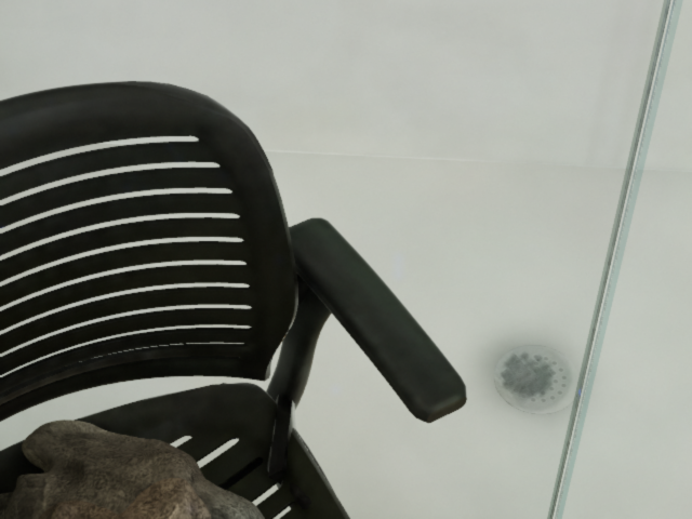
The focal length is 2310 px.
Q1. Distance from pixel <52, 423> to the black chair seen at <323, 278>? No need to be exact.
A1. About 0.3 meters

Q2. what is distance of the black chair seen at <323, 278> to the camera
No need to be exact.
A2. About 2.0 meters

Q3. How far is the dark cloth seen at <135, 464> from me, looking through this camera? No need to be exact.
A3. About 2.0 meters

Q4. Roughly how far is the dark cloth seen at <135, 464> from pixel <227, 171> in the actual scene? No need to be exact.
A4. About 0.3 meters

Q5. What distance separates pixel <330, 245> from the camera? No need to be exact.
A5. About 2.1 meters

